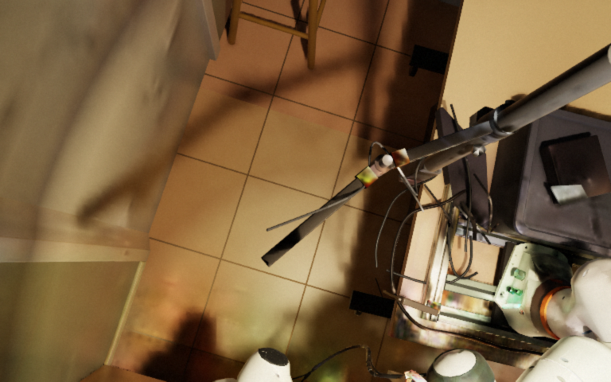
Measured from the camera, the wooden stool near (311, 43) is 192 centimetres away.
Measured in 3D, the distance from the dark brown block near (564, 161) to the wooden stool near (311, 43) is 112 centimetres.
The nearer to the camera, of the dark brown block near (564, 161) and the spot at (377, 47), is the dark brown block near (564, 161).
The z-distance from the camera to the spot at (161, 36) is 141 centimetres.
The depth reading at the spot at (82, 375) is 161 centimetres.
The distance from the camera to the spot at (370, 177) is 76 centimetres.
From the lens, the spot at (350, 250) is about 203 centimetres away.
